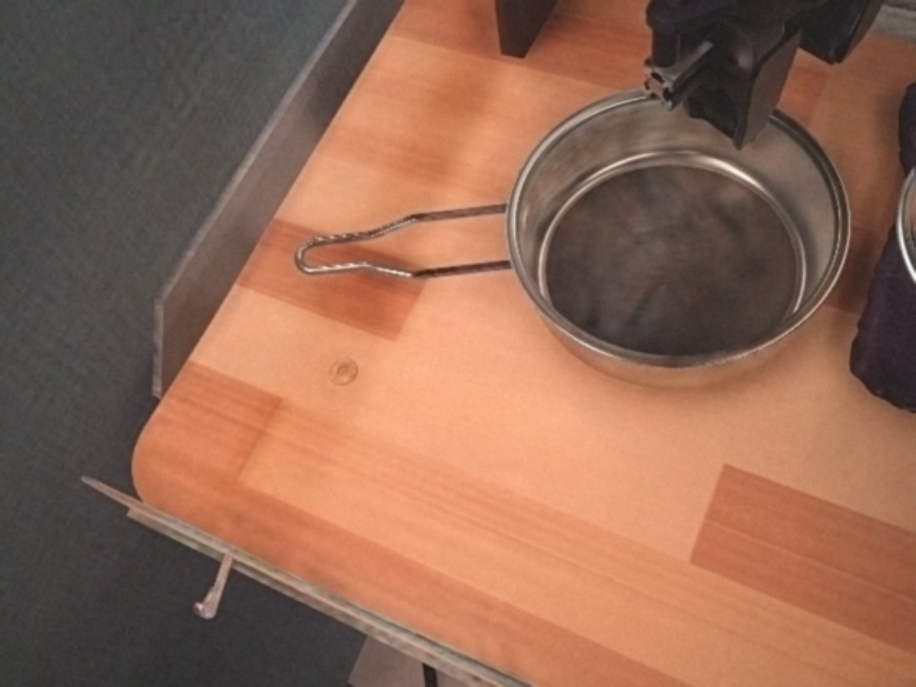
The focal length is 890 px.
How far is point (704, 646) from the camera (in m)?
0.23
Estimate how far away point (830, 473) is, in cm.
24.6
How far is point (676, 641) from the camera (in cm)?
23.3
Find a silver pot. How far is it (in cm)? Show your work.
Pixel: (709, 259)
Endpoints: (557, 341), (595, 101)
Span in pixels = √((595 - 557)² + (341 - 101)²) = 243 px
Physical span ≈ 7.7 cm
Distance = focal length · physical span / span in pixels = 890 · 7.7 / 243 = 28.2 cm
